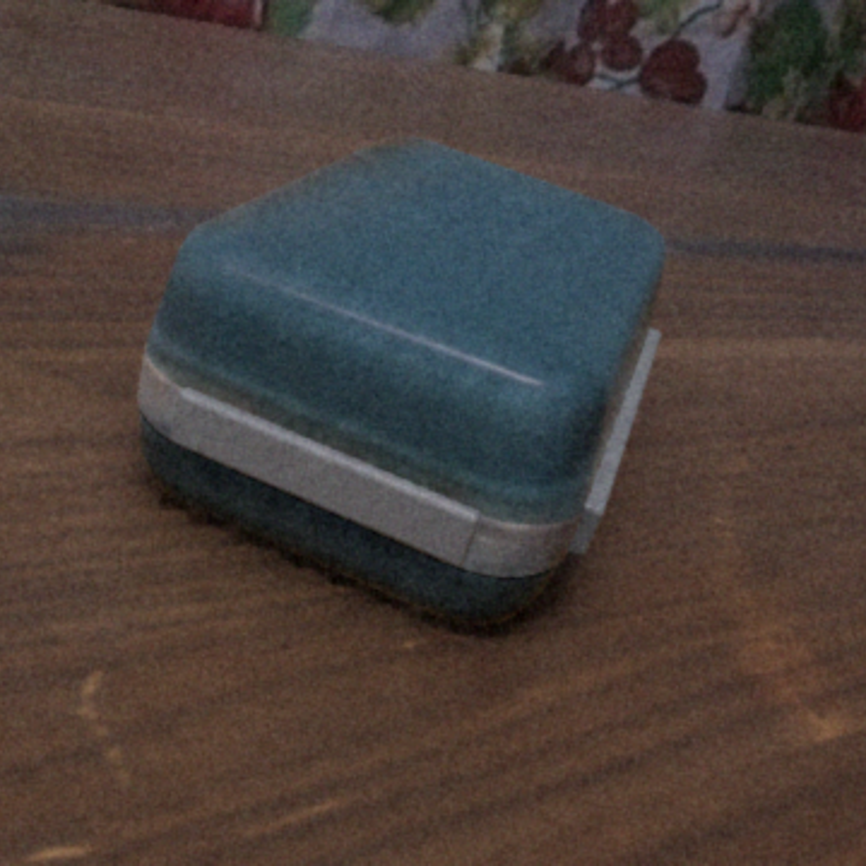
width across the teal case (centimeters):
8
